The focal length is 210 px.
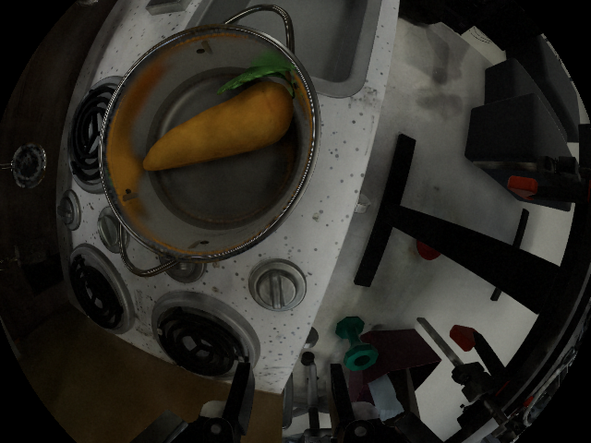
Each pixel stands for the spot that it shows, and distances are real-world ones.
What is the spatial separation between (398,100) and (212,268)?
2.775 feet

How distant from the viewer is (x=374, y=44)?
145 mm

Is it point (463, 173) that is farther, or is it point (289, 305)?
point (463, 173)

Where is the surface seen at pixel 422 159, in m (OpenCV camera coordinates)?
(0.499, -0.245, 0.717)

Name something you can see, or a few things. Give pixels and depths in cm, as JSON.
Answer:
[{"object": "hob knob", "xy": [278, 286], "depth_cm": 17.0}, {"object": "carrot plush toy", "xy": [243, 113], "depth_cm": 10.0}, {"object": "paper", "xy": [388, 400], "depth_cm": 51.1}, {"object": "green hourglass-shaped stand", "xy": [347, 328], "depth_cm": 83.3}]

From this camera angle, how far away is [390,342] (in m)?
0.782

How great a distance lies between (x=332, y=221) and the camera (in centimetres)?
18.0

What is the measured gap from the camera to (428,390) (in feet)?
3.479

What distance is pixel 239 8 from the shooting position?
0.173m

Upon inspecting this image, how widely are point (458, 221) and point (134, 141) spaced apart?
1077 mm

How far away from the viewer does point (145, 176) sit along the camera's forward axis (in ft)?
0.422

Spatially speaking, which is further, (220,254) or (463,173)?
(463,173)

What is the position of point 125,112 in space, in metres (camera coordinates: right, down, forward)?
(-0.108, -0.069, 0.093)

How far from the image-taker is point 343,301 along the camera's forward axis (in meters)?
0.834

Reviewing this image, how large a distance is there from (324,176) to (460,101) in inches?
39.60

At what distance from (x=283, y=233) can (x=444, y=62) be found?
43.42 inches

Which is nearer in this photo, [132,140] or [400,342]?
[132,140]

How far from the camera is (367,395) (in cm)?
79.6
